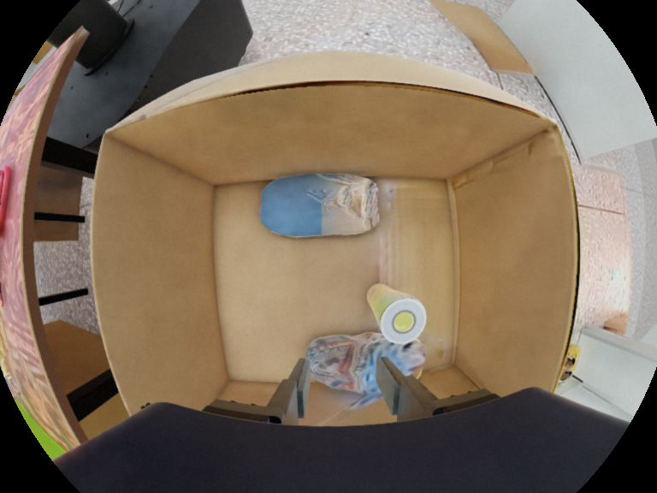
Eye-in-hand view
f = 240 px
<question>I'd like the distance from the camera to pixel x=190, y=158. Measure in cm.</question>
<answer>28.6 centimeters.</answer>
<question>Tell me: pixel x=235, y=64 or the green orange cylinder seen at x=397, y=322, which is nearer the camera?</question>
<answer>The green orange cylinder seen at x=397, y=322.</answer>
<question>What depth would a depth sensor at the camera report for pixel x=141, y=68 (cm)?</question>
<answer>27.0 centimeters.</answer>
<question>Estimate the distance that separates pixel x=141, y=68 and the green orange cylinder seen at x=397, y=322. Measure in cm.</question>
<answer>63.8 centimeters.</answer>
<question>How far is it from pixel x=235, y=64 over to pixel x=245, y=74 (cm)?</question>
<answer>50.0 centimeters.</answer>
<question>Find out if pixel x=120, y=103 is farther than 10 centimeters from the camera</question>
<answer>Yes.</answer>
